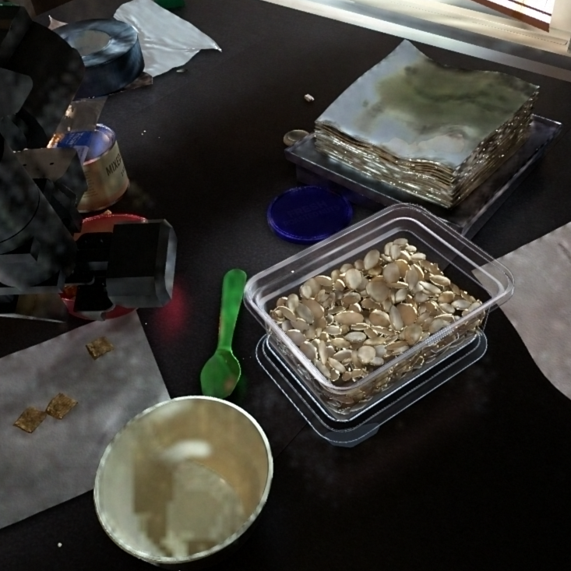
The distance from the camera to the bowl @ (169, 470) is 0.448 m.
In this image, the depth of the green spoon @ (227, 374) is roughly 0.519 m.
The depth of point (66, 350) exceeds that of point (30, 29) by 0.178 m.
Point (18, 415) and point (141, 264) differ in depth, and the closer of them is point (141, 264).
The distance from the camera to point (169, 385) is 0.519 m.
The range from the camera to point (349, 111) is 0.646 m.
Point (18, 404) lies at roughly 0.512 m from the camera.
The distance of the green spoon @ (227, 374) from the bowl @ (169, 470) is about 0.099 m.
